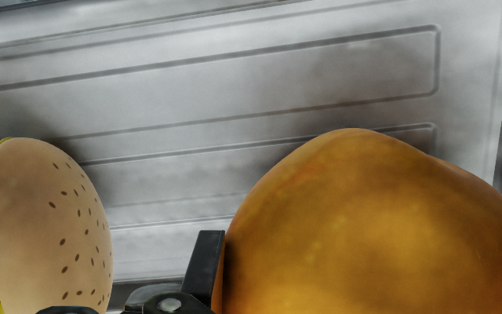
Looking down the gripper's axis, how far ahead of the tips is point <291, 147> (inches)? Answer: 0.9 in
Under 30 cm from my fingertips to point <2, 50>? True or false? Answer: true
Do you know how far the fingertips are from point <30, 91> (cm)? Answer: 11.4 cm
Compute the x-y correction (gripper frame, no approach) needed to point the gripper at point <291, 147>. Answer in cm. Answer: left: 2.4 cm, up: 2.4 cm
